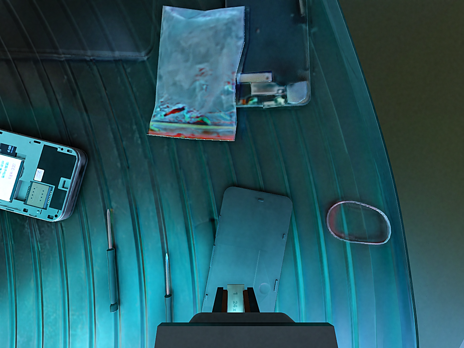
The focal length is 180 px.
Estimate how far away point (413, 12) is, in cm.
15.9
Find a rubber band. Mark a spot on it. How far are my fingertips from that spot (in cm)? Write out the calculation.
Where the fingertips would meet: pixel (235, 300), depth: about 11.9 cm
Rubber band: pixel (327, 220), depth: about 14.9 cm
Forward = object depth - fingertip depth = 14.9 - 11.9 = 3.0 cm
Right of the fingertips: about 7.5 cm
Down from the fingertips: about -4.5 cm
Straight-line distance = sqrt(forward^2 + right^2 + down^2) = sqrt(3.0^2 + 7.5^2 + (-4.5)^2) = 9.2 cm
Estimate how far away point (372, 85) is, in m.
0.156
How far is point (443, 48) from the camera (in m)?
0.157
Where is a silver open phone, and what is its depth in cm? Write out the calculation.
Position in the image: (51, 198)
Edge pixels: (26, 215), (45, 140)
Size in pixels = sqrt((45 - 26)^2 + (215 - 140)^2) = 77 px
Physical size: about 5.9 cm
Depth = focal length * physical size / size in pixels = 180 * 5.9 / 77 = 13.8 cm
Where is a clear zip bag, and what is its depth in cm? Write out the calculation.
Position in the image: (183, 76)
Edge pixels: (190, 138), (202, 10)
Size in pixels = sqrt((202 - 190)^2 + (138 - 10)^2) = 129 px
Physical size: about 10.4 cm
Depth = focal length * physical size / size in pixels = 180 * 10.4 / 129 = 14.5 cm
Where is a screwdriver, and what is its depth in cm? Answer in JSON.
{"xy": [168, 307], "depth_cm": 14.3}
